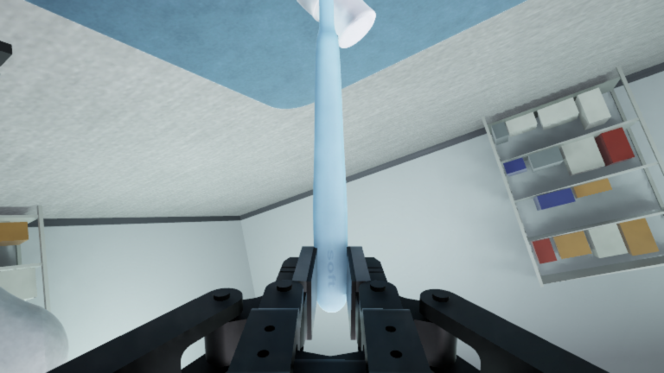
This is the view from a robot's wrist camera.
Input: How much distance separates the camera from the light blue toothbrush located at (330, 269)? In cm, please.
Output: 15.2
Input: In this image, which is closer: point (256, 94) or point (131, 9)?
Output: point (131, 9)
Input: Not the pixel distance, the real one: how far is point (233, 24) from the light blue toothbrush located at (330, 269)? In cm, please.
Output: 41.2
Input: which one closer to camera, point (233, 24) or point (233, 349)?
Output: point (233, 349)
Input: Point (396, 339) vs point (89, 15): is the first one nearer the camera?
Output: Yes
